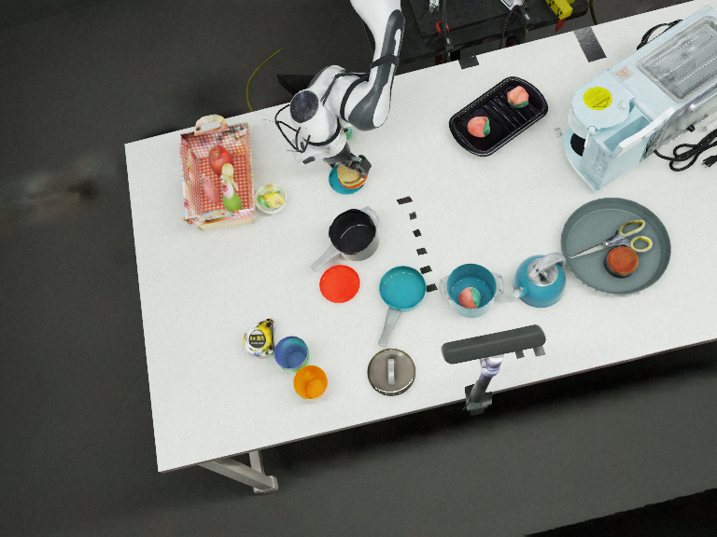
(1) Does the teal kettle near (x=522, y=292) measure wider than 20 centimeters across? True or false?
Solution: false
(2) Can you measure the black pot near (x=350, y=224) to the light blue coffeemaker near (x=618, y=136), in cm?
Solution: roughly 67 centimeters
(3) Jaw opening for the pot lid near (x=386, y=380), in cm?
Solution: Close to 11 centimeters.
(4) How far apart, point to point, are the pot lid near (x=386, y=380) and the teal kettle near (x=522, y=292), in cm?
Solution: It comes to 37 centimeters.
